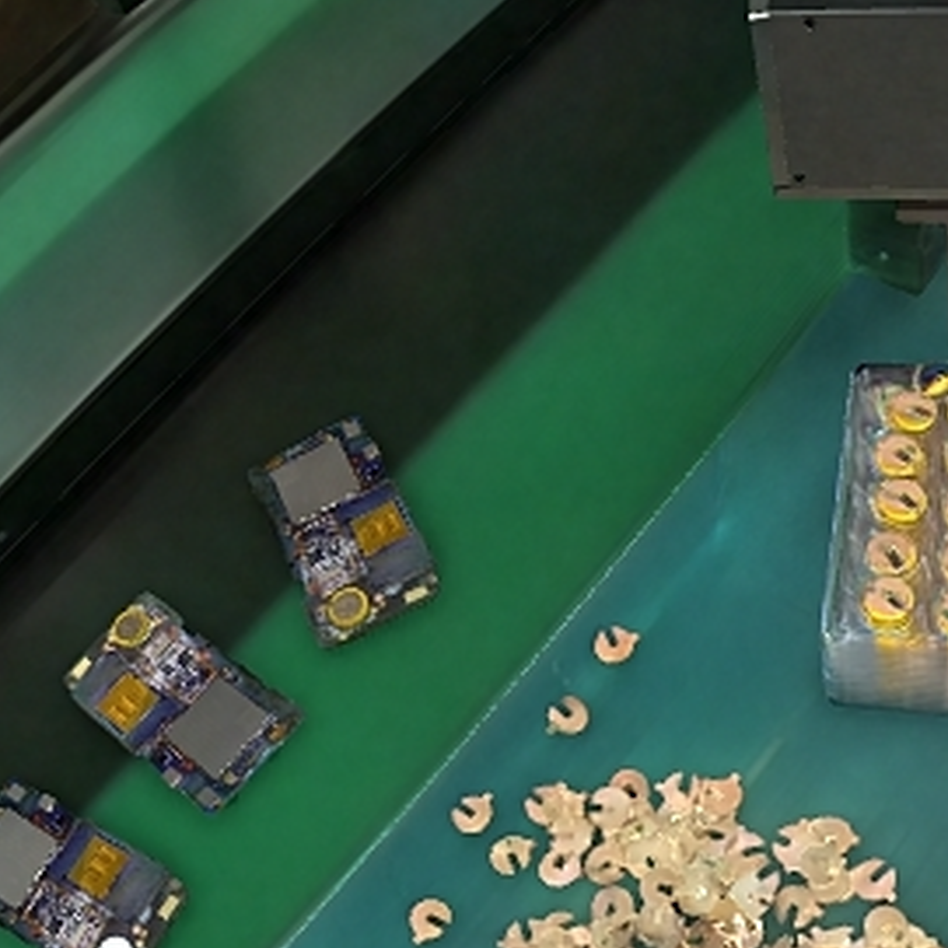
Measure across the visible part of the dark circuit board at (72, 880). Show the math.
Real size ≈ 6.9 cm
Edge pixels: (30, 944), (107, 829)
Size in pixels = sqrt((107 - 30)^2 + (944 - 829)^2) = 138 px
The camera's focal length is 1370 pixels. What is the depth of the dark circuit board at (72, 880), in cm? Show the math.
Distance from the camera = focal length * real size / size in pixels = 1370 * 6.9 / 138 = 68.5 cm
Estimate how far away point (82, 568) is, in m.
0.757
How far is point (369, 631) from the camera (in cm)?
67.0
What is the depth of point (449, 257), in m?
0.788
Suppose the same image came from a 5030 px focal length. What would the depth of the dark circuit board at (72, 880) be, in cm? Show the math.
Distance from the camera = focal length * real size / size in pixels = 5030 * 6.9 / 138 = 251.5 cm
